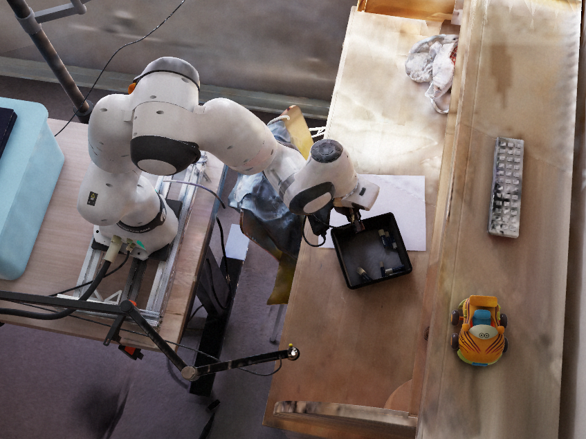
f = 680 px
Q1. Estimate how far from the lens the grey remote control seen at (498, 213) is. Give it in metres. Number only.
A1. 1.30

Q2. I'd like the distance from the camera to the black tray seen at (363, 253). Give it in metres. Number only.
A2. 1.76

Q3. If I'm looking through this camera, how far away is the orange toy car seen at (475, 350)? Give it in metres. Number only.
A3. 1.18

